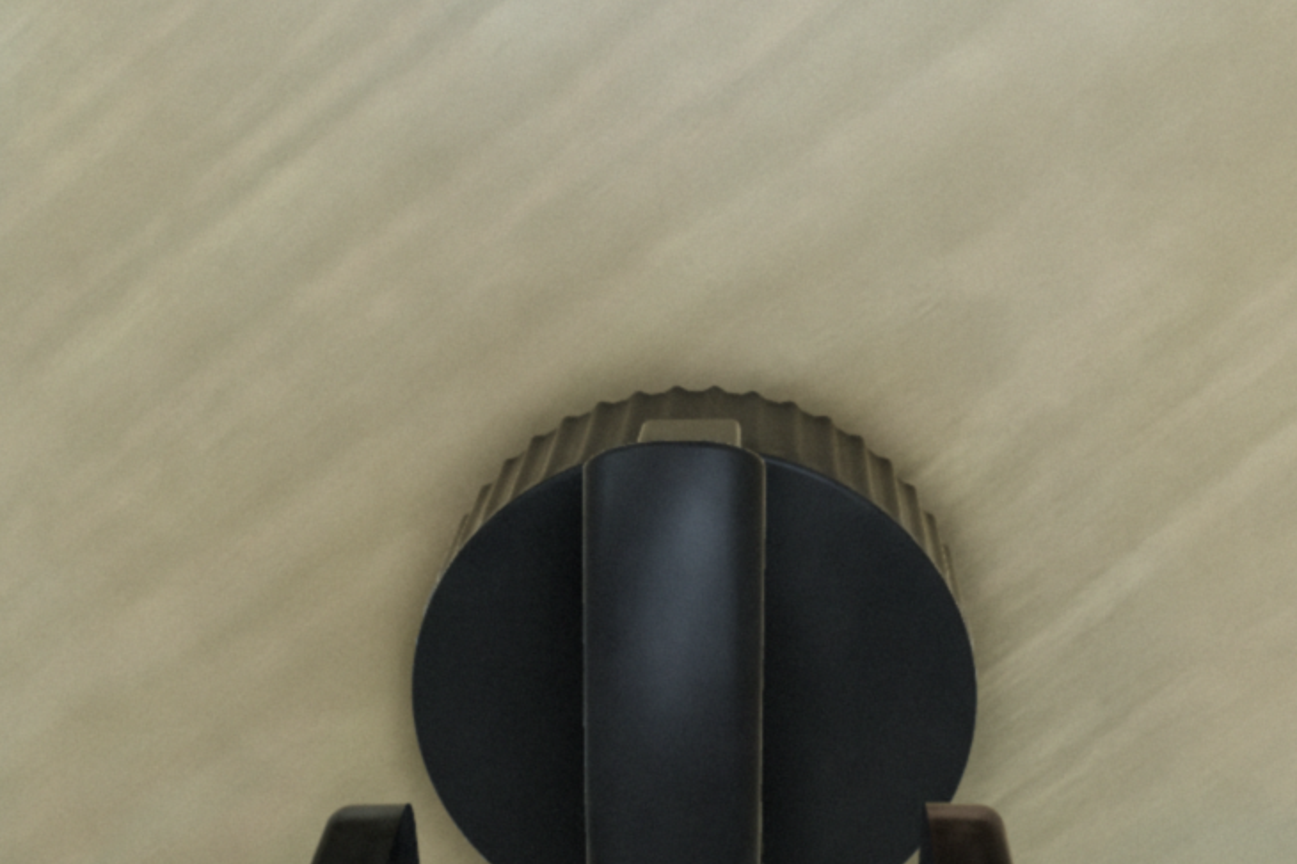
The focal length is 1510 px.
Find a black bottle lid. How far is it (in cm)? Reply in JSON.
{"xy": [667, 713], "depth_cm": 13.2}
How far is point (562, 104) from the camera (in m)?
0.180
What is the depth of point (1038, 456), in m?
0.193
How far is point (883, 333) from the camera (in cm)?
18.8
